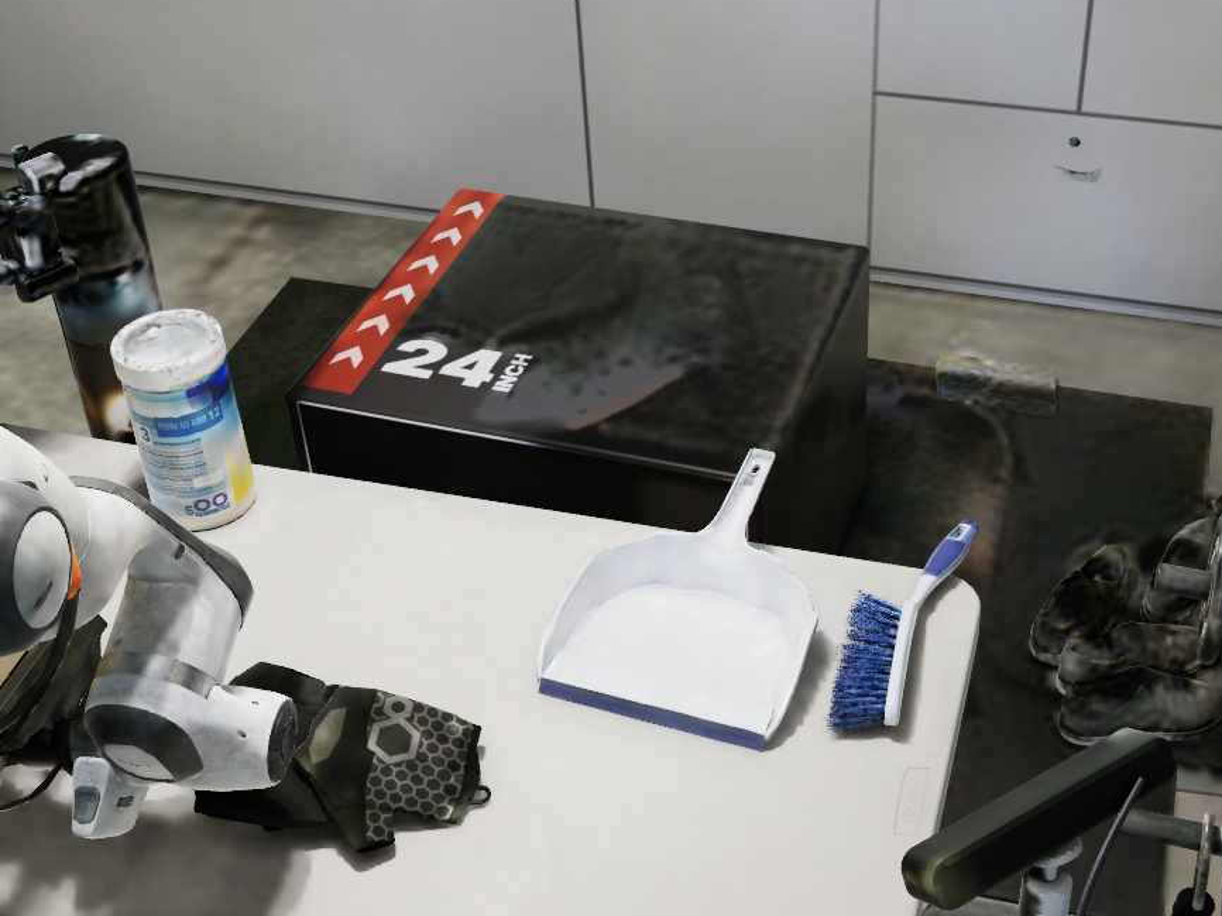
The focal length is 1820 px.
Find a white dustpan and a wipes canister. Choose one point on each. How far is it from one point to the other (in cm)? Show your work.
White dustpan: pixel (637, 634), depth ≈ 177.4 cm
Wipes canister: pixel (188, 445), depth ≈ 184.8 cm
Difference across the image ≈ 49.3 cm
Depth difference = 184.8 − 177.4 = 7.4 cm
Distance = √(difference across the image² + depth difference²) = √(49.3² + 7.4²) = 49.9 cm
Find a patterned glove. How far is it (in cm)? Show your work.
Pixel: (435, 779)
Opposite edges: (347, 685), (440, 822)
Apparent size = √((440 − 347)² + (822 − 685)²) = 166 px
Actual size ≈ 15.3 cm
Distance from the camera = focal length × actual size ÷ apparent size = 1820 × 15.3 ÷ 166 = 167.7 cm
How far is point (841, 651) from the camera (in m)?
1.701
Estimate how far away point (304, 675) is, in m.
1.692
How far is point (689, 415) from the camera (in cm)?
265.1
